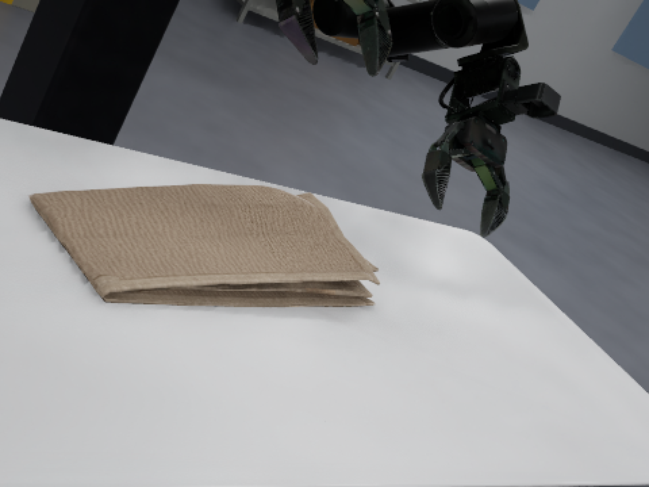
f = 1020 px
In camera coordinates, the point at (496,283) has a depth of 1.56 metres.
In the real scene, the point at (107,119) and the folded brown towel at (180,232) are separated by 0.71 metres, point to point.
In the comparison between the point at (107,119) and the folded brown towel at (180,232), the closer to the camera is the folded brown towel at (180,232).
